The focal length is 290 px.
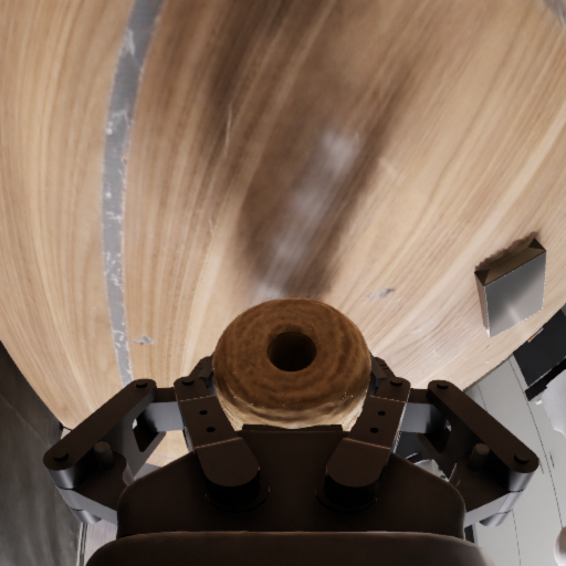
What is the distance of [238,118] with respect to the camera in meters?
0.14

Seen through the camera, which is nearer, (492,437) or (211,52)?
(492,437)

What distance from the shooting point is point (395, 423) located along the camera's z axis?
0.226 feet

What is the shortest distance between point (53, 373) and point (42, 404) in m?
0.31

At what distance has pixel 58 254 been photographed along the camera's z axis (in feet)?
0.65

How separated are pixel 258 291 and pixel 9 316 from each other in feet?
1.18

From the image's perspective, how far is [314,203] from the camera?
171 mm

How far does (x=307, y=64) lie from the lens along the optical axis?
0.380 ft

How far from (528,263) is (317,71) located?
0.683ft

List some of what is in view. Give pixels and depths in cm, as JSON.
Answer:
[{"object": "black flat box", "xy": [516, 297], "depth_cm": 19.6}]

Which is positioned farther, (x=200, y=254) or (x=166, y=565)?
(x=200, y=254)

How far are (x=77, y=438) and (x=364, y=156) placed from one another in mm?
182

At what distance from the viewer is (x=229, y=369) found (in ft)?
0.36

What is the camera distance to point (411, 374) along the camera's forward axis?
0.31m

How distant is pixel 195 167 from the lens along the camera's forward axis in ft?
0.51

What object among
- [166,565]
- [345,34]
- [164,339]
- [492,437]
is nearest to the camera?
[166,565]

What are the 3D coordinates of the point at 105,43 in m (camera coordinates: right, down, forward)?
(-0.099, -0.133, 0.098)

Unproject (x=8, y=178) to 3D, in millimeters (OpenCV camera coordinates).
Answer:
(-222, -84, 145)
